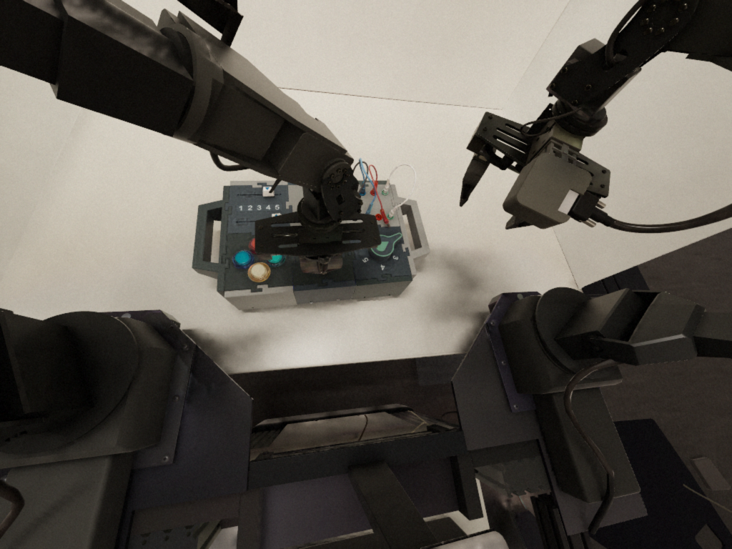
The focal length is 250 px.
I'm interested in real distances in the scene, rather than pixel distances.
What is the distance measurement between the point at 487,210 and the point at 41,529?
2.696 ft

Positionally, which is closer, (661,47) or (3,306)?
(661,47)

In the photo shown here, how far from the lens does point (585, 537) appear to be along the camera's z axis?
1.041ft

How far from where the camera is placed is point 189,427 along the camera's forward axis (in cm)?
29.5

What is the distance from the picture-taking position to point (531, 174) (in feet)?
0.691

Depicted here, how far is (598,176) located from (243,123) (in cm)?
34.0

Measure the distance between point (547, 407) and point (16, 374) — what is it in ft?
1.762

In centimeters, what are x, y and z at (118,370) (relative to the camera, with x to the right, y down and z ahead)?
(-23.9, 9.3, 24.6)

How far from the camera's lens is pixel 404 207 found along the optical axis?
1.681ft

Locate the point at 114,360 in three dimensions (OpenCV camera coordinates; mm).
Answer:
(-246, 84, 249)

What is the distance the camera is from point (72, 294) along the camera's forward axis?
423mm

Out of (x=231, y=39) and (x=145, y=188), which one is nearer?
(x=231, y=39)

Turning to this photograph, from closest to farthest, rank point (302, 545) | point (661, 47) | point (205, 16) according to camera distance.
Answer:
point (205, 16), point (661, 47), point (302, 545)

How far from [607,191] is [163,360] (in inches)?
20.27

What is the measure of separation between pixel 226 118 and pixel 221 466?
1.134 ft

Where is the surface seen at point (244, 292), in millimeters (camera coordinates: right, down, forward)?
(-185, 28, 386)

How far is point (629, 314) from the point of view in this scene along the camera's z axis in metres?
0.296

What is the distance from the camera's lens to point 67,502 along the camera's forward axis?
0.226 meters

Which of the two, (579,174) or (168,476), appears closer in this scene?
(579,174)

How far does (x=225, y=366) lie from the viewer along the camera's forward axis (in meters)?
0.419

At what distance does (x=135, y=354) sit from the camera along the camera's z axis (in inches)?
9.98

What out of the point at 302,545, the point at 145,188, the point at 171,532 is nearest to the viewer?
the point at 171,532

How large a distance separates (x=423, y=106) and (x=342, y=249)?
2.299 feet
